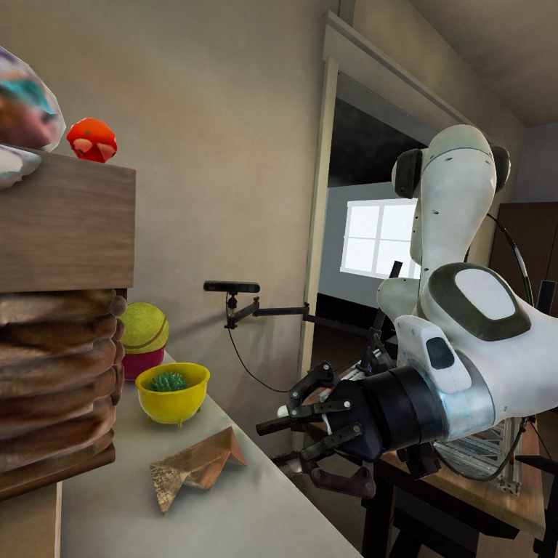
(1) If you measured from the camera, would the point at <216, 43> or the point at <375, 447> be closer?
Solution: point at <375, 447>
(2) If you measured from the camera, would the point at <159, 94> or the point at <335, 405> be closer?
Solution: point at <335, 405>
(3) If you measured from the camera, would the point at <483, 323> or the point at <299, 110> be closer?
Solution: point at <483, 323>
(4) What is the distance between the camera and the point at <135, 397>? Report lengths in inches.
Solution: 11.6
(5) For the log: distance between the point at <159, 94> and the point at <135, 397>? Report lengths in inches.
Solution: 37.5
